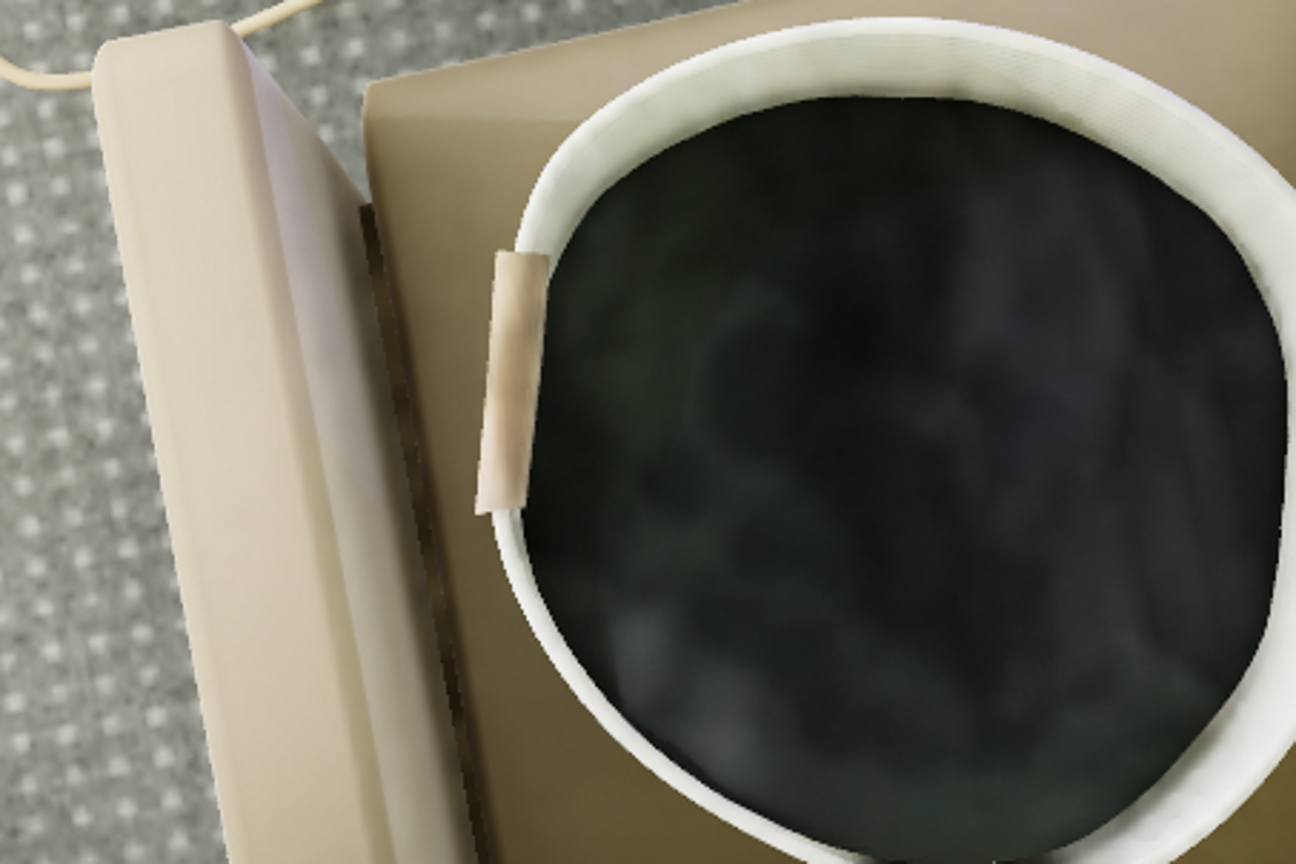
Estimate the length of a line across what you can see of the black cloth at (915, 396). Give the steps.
Actual size ≈ 36.8 cm
Edge pixels: (862, 855), (951, 97)
Apparent size = √((951 - 862)² + (855 - 97)²) = 763 px
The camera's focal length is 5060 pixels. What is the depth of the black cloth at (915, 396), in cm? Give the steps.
Depth = focal length × actual size / apparent size = 5060 × 36.8 / 763 = 244.0 cm
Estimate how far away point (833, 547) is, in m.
2.328
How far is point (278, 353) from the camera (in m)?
2.439
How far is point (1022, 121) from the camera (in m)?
2.441
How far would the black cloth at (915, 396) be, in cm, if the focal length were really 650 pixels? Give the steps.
Depth = focal length × actual size / apparent size = 650 × 36.8 / 763 = 31.3 cm
